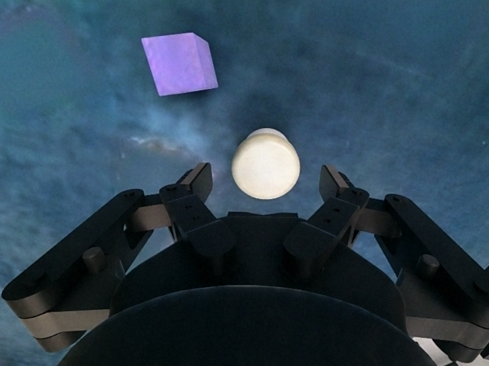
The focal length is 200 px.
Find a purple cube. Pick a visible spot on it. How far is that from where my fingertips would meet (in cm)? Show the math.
Where the fingertips would meet: pixel (265, 173), depth: about 15.5 cm
Purple cube: pixel (192, 63), depth: about 14.3 cm
Forward = object depth - fingertip depth = 14.3 - 15.5 = -1.2 cm
Right of the fingertips: about -5.1 cm
Down from the fingertips: about -7.8 cm
Total distance = sqrt(forward^2 + right^2 + down^2) = sqrt((-1.2)^2 + (-5.1)^2 + (-7.8)^2) = 9.4 cm
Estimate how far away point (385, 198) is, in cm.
10.0
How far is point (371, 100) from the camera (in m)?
0.18
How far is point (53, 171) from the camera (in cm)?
21.8
